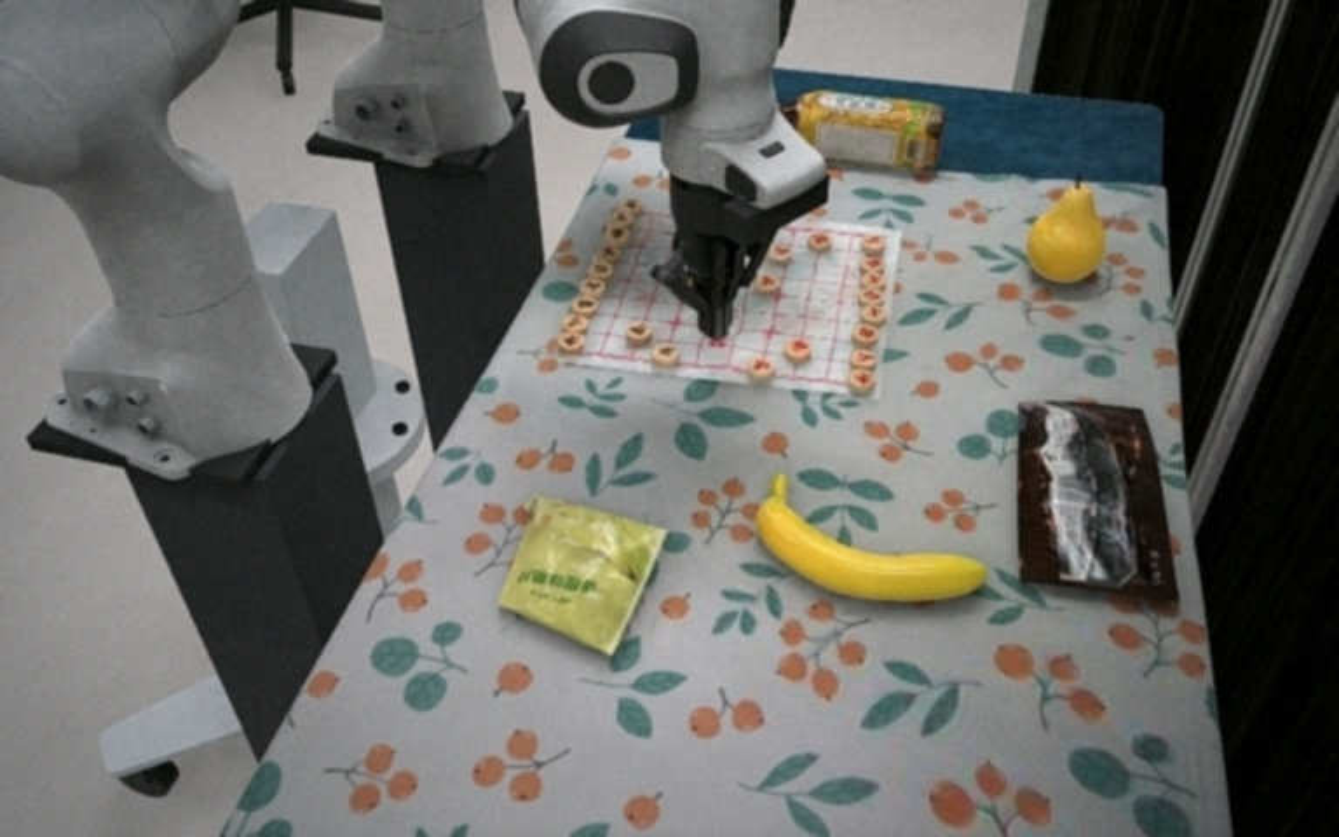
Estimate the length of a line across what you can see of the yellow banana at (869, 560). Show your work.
Physical span ≈ 15.6 cm
Edges: (758, 510), (950, 596)
Span in the image = √((950 - 758)² + (596 - 510)²) = 210 px
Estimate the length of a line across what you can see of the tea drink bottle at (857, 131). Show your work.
Physical span ≈ 7.1 cm
Edges: (854, 161), (862, 96)
Span in the image = √((862 - 854)² + (161 - 96)²) = 65 px
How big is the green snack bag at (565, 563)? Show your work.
Physical span ≈ 10.4 cm
Edges: (519, 545), (641, 593)
Span in the image = √((641 - 519)² + (593 - 545)²) = 131 px
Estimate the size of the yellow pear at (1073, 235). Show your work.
Physical span ≈ 7.6 cm
Edges: (1040, 273), (1095, 211)
Span in the image = √((1095 - 1040)² + (273 - 211)²) = 83 px
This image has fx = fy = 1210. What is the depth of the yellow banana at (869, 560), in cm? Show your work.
Depth = focal length · physical span / span in the image = 1210 · 15.6 / 210 = 89.9 cm
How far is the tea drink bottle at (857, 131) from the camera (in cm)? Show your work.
Depth = focal length · physical span / span in the image = 1210 · 7.1 / 65 = 132.2 cm
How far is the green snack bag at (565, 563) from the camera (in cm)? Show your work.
Depth = focal length · physical span / span in the image = 1210 · 10.4 / 131 = 96.1 cm
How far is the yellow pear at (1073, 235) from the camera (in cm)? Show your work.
Depth = focal length · physical span / span in the image = 1210 · 7.6 / 83 = 110.8 cm
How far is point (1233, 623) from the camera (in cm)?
107.1
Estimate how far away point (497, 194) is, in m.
1.404
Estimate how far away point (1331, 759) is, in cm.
88.6
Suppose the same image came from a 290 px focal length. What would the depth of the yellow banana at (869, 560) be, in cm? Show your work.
Depth = focal length · physical span / span in the image = 290 · 15.6 / 210 = 21.5 cm
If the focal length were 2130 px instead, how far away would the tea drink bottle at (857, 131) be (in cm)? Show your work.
Depth = focal length · physical span / span in the image = 2130 · 7.1 / 65 = 232.7 cm
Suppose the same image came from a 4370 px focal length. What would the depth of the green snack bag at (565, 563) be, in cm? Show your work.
Depth = focal length · physical span / span in the image = 4370 · 10.4 / 131 = 346.9 cm
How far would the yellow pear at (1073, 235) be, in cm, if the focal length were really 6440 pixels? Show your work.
Depth = focal length · physical span / span in the image = 6440 · 7.6 / 83 = 589.7 cm
